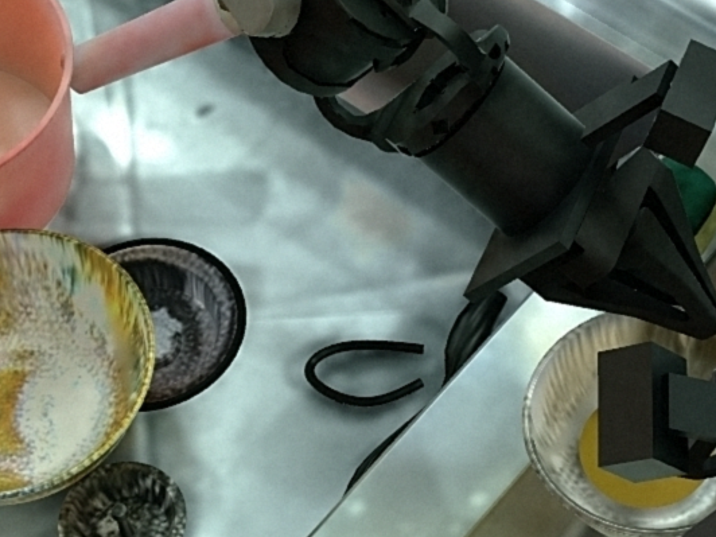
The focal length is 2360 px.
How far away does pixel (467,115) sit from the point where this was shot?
97.2cm
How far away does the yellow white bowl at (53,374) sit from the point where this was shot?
135.8cm
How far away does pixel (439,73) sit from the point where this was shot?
100.2cm
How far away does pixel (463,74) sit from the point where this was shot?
97.0cm
